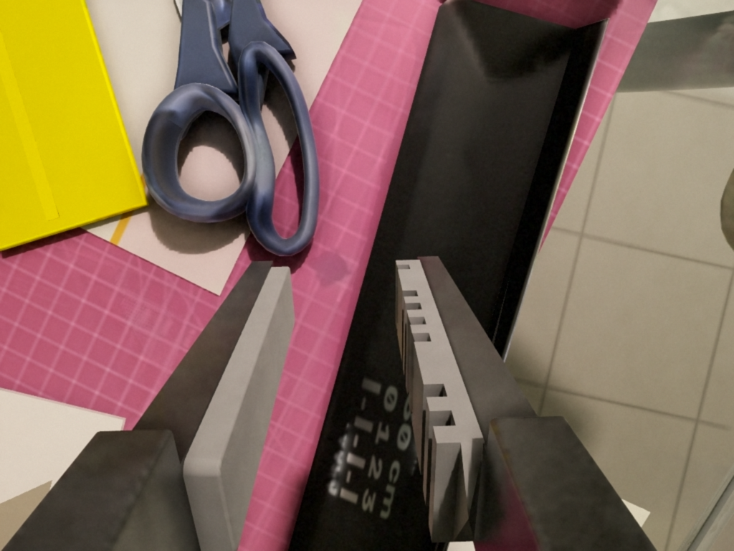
> What's the depth of the surface at [431, 209] in this frame? Reply in plain English.
The camera depth at the surface at [431, 209] is 17.5 cm.
> Report the depth value at the surface at [277, 283]. Reply in plain English.
In camera coordinates, the surface at [277, 283] has a depth of 7.0 cm.
> Depth estimate for the blue handled scissors located at [197, 79], please. Reply in plain English.
The blue handled scissors located at [197, 79] have a depth from the camera of 16.5 cm.
> For this image, determine the depth of the surface at [369, 61]. Reply in plain English.
Looking through the camera, the surface at [369, 61] is about 17.6 cm away.
> the depth at the surface at [363, 425]? Reply in plain English.
The camera is separated from the surface at [363, 425] by 17.6 cm.
> Has the surface at [486, 27] got more than 28 cm of space between it and the camera?
nope
> Depth to the surface at [65, 199], please. Reply in plain English.
The surface at [65, 199] sits 17.3 cm from the camera.
> Checking: how far is the surface at [284, 481] from my camera right now? Reply in plain English.
In this image, the depth of the surface at [284, 481] is roughly 17.9 cm.
